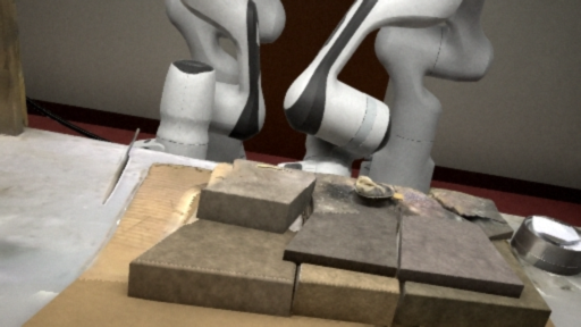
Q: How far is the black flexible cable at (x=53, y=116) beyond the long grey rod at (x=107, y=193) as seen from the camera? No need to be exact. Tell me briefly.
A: About 35 cm further away.
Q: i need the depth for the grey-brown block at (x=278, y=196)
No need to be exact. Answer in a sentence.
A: It's about 52 cm away.
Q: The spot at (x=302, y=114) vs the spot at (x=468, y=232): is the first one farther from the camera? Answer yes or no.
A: yes
